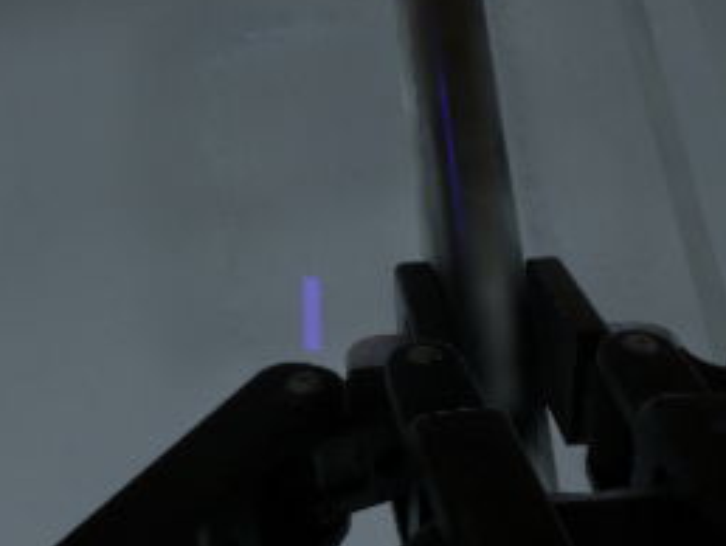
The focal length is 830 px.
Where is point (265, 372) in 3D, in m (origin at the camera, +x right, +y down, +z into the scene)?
(-0.014, 0.015, 0.120)

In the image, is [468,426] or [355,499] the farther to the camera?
[355,499]

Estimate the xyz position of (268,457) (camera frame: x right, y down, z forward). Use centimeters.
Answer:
(-1.2, 2.4, 10.6)

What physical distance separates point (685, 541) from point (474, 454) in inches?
0.97

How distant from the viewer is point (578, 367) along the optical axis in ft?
0.449

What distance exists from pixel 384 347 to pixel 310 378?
0.078ft

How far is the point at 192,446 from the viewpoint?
0.105 meters

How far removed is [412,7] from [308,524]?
0.116 m

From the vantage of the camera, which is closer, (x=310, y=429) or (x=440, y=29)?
(x=310, y=429)

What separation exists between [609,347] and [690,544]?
4.1cm

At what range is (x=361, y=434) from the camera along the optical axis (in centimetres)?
11.9

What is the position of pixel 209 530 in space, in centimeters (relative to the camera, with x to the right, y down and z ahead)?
(-1.8, 3.0, 9.6)

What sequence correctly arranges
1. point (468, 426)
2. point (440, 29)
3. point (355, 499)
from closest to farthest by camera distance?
point (468, 426) < point (355, 499) < point (440, 29)

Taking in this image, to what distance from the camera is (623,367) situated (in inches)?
4.75

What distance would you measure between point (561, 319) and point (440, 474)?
59mm

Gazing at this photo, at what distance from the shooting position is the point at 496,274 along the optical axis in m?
0.160

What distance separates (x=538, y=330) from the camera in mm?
160

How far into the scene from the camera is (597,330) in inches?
5.37

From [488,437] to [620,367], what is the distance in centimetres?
3.3

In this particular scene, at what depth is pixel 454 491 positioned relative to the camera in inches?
3.50

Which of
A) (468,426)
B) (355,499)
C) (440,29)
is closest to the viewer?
(468,426)

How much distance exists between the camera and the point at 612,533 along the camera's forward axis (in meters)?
0.092
